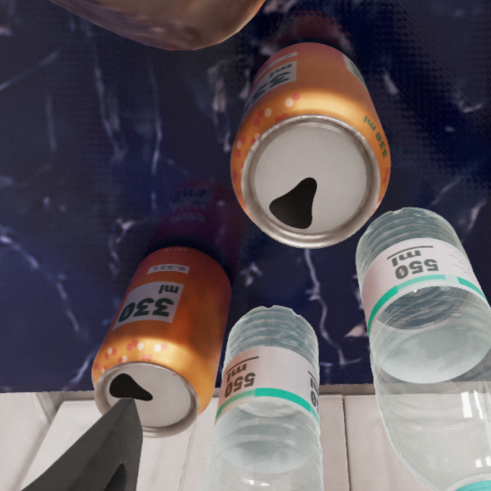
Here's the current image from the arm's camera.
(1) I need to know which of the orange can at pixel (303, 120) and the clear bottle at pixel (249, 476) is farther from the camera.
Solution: clear bottle
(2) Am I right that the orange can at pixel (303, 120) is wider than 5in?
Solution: No
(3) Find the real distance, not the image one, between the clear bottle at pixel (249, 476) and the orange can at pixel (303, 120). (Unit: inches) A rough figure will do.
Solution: 6
